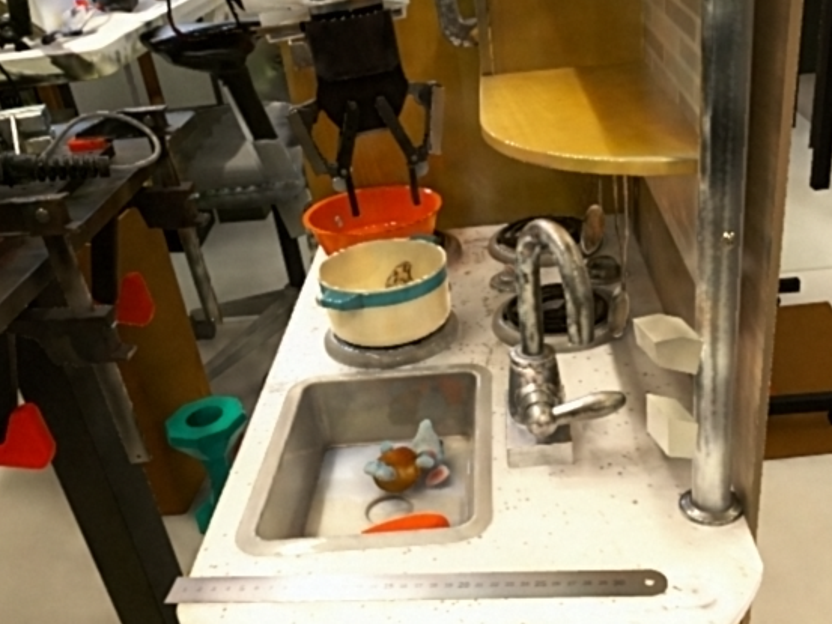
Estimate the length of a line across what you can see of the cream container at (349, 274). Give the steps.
Real size ≈ 12.3 cm
Edges: (320, 303), (448, 282)
Apparent size = sqrt((448 - 320)^2 + (303 - 282)^2) = 130 px
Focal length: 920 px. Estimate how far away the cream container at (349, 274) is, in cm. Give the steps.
Distance from the camera = focal length * real size / apparent size = 920 * 12.3 / 130 = 87.0 cm
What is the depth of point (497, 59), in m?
0.742
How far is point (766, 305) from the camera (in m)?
0.528
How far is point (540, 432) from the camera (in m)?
0.671
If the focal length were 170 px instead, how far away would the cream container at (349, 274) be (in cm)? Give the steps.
Distance from the camera = focal length * real size / apparent size = 170 * 12.3 / 130 = 16.1 cm
